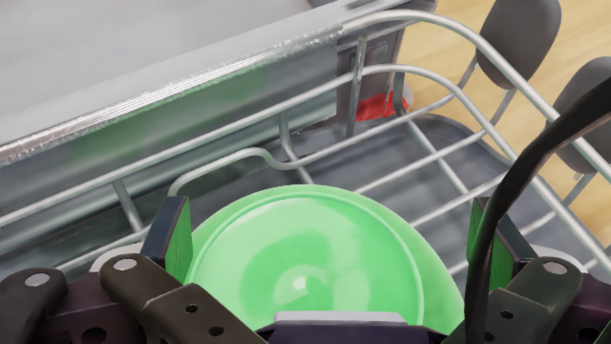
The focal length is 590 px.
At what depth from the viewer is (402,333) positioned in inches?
4.58

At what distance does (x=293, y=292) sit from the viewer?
21.4 centimetres

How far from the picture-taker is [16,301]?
0.402 ft

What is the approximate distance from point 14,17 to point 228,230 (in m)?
0.334

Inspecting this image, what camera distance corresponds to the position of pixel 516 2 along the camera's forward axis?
0.287 meters

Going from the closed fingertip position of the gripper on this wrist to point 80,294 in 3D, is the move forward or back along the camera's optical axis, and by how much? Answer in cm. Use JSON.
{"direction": "back", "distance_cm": 5.9}

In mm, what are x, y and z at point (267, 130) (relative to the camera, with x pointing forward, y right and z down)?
(320, -20, -23)

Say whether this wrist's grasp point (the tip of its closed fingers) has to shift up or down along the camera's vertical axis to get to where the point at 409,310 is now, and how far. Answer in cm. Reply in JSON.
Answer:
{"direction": "down", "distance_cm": 3.7}

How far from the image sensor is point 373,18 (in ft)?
0.952

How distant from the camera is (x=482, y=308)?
0.088 m

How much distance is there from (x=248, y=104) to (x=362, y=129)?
0.090 metres

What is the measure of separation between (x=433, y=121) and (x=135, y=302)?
0.279 meters

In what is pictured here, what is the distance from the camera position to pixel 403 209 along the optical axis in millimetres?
341

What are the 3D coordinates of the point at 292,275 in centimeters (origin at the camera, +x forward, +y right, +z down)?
(21.8, -0.5, 3.8)

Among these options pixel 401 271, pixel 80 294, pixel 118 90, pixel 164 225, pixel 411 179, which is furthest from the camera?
pixel 411 179

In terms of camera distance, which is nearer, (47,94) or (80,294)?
(80,294)

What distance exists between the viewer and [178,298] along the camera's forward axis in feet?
0.384

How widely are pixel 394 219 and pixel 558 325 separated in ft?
0.347

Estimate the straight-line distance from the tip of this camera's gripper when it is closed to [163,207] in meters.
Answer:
0.055

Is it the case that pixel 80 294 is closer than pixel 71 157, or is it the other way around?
pixel 80 294

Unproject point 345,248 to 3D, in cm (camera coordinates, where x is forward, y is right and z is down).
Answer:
(22.4, 1.5, 2.9)

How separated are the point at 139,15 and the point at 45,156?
0.759ft

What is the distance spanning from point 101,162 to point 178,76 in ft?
0.180

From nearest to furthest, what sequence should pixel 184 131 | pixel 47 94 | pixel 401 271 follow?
pixel 401 271
pixel 184 131
pixel 47 94

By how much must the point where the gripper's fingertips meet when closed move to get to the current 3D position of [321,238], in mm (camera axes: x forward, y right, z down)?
(32, -2, 13)

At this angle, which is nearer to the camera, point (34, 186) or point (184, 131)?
point (34, 186)

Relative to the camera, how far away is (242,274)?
218mm
